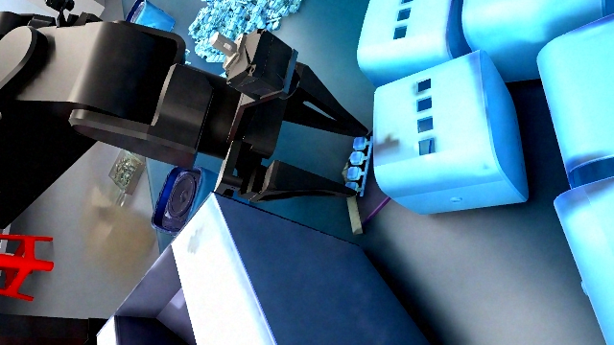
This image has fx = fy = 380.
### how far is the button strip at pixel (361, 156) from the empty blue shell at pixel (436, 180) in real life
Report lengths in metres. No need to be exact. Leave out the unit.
0.11

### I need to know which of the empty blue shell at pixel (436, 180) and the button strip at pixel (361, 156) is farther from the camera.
button strip

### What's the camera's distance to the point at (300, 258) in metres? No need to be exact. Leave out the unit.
0.20

